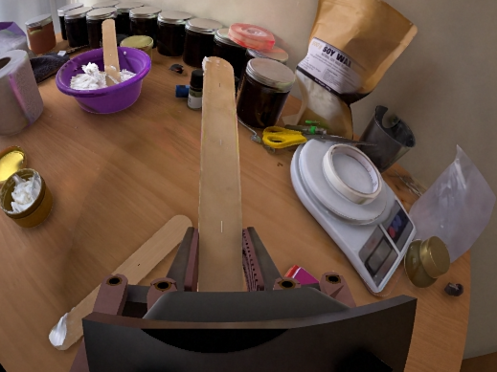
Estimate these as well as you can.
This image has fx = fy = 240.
Euclidean distance to the brown wax bag at pixel 334,63 from fingertips (inches) = 11.8
fingertips to the white kitchen scale at pixel 353,231 (inches) = 8.4
